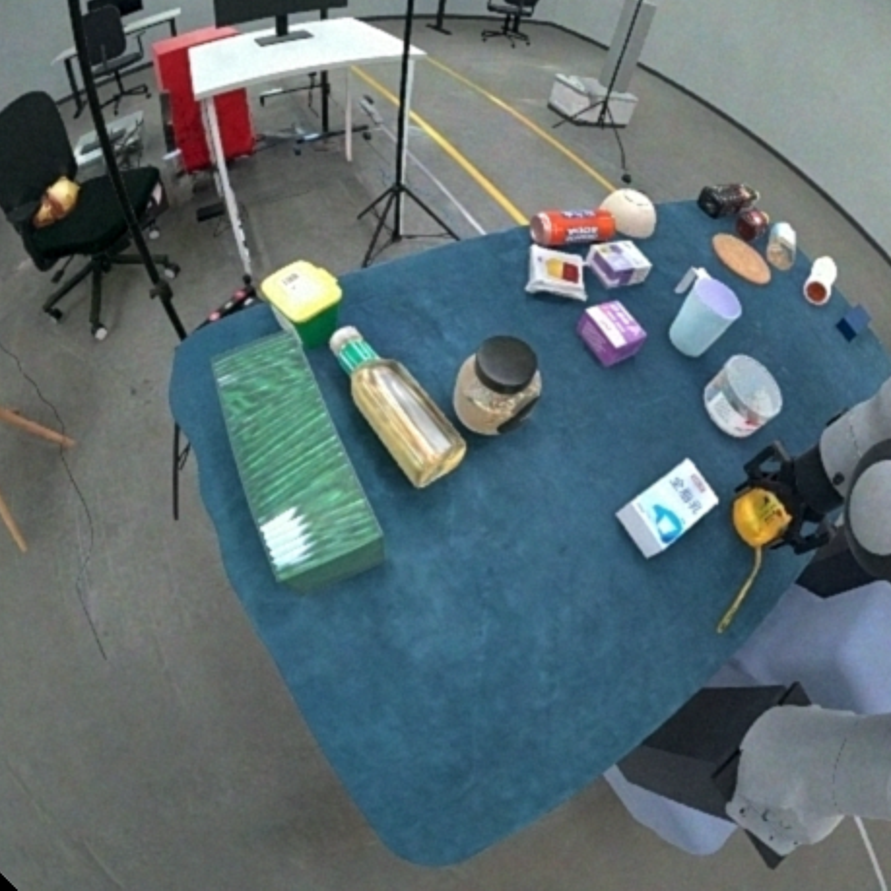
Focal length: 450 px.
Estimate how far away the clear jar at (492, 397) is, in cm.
47.2
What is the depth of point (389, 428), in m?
0.441
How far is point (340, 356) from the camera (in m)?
0.492
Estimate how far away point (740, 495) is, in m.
0.500
